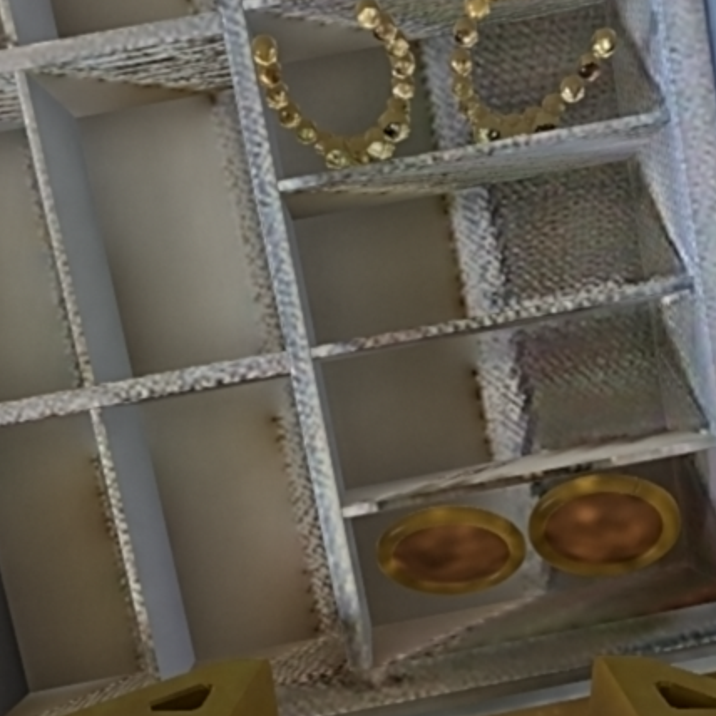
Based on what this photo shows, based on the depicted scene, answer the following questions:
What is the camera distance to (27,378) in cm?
14.7

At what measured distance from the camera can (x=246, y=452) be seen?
0.479 feet

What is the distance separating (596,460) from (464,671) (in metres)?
0.04

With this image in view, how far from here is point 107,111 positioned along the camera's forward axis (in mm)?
148

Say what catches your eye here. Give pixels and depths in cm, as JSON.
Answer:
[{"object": "gold hoop earring", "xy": [465, 35], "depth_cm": 12.5}]

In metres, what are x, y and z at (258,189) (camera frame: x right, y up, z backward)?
(-0.014, 0.023, -0.126)

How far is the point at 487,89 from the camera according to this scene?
0.486ft

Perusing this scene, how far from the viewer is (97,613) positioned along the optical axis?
0.14 meters

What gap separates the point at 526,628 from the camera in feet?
0.42

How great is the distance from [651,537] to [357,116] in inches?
3.40

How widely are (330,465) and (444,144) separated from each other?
60 mm

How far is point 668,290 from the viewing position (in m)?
0.13

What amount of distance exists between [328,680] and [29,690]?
5.9 centimetres

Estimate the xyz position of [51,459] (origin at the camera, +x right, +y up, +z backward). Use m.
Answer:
(-0.053, -0.019, -0.146)

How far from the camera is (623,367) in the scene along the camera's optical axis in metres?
0.15
